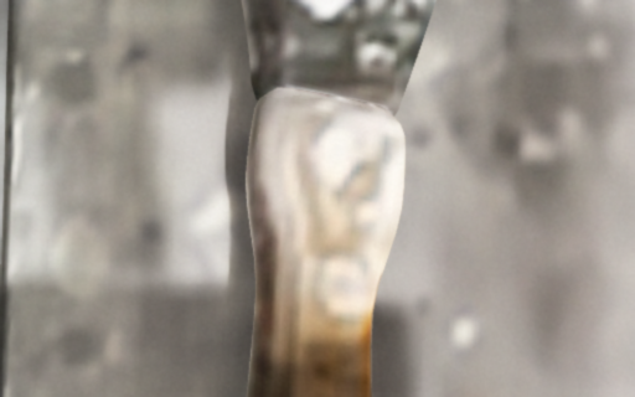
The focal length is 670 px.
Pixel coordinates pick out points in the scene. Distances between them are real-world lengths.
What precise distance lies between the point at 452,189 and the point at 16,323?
91 mm

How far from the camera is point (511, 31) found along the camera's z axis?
132 mm

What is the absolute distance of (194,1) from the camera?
135 millimetres

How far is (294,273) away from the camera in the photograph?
0.103 m

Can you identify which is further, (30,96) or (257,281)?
(30,96)

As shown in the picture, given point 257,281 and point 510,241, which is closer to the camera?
point 257,281

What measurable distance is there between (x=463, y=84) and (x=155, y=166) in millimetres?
64

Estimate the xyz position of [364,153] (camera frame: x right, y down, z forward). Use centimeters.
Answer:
(0.7, -0.7, 10.2)

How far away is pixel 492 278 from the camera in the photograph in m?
0.133

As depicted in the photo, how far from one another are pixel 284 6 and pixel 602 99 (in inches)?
2.39

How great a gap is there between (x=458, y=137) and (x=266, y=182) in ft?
0.165

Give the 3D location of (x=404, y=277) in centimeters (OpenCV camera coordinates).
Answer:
(1.8, 1.6, 14.1)

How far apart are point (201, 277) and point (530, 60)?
3.03 inches

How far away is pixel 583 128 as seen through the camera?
0.125 metres

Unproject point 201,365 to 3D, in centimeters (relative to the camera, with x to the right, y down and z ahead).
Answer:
(-2.3, 3.3, 13.5)

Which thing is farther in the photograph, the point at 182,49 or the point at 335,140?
the point at 182,49

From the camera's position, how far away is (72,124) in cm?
13.4

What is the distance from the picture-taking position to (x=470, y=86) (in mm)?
136

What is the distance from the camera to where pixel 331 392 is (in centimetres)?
10.2

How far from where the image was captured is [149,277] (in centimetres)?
13.3
